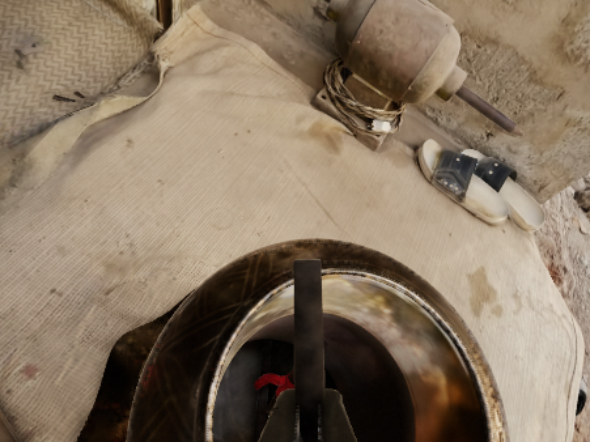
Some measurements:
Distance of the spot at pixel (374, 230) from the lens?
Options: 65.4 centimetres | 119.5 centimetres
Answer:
65.4 centimetres
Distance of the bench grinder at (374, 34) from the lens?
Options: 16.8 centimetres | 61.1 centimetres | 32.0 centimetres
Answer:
61.1 centimetres
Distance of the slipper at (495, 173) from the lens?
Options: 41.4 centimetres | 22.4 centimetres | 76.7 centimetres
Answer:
76.7 centimetres
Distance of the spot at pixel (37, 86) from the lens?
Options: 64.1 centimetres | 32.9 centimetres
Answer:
64.1 centimetres
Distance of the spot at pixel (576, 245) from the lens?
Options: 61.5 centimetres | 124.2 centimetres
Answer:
124.2 centimetres
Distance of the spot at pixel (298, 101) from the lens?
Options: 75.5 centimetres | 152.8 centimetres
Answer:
75.5 centimetres
